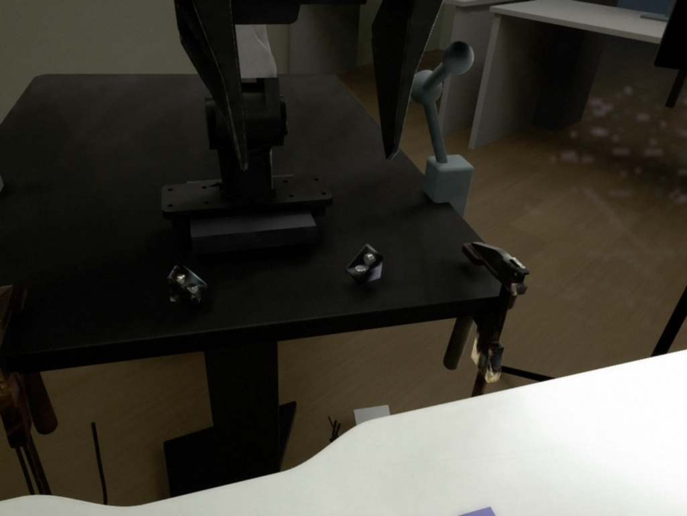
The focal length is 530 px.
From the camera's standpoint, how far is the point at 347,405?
55.74 inches

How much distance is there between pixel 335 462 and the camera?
42.7 cm

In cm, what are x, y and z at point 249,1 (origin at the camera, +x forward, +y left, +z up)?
(25.8, 4.6, 12.5)

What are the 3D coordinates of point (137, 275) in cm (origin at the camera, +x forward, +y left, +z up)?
(57.7, 22.4, -1.9)

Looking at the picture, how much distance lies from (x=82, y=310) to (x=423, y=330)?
4.196ft

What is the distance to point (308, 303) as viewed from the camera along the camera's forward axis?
21.97 inches

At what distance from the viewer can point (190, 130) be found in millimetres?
942

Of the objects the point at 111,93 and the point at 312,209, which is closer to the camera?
the point at 312,209

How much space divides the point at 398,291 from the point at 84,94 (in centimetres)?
83.4

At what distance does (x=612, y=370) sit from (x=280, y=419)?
0.941 meters

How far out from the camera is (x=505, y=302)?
0.575 metres

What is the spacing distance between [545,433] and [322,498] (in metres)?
0.204

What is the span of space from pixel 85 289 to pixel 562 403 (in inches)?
19.16

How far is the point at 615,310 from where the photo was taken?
5.993 ft

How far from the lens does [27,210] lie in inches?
26.54

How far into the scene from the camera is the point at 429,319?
0.582 meters

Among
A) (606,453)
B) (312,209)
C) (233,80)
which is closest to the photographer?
(233,80)

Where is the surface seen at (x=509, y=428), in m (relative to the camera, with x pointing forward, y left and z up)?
(0.464, -0.146, -0.149)

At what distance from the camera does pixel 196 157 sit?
84.6 cm

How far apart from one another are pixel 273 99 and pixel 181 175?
0.985ft

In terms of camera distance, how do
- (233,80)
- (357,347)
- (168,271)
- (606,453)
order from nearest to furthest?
1. (233,80)
2. (606,453)
3. (168,271)
4. (357,347)

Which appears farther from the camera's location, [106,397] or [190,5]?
[106,397]

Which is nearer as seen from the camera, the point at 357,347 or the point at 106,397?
the point at 106,397
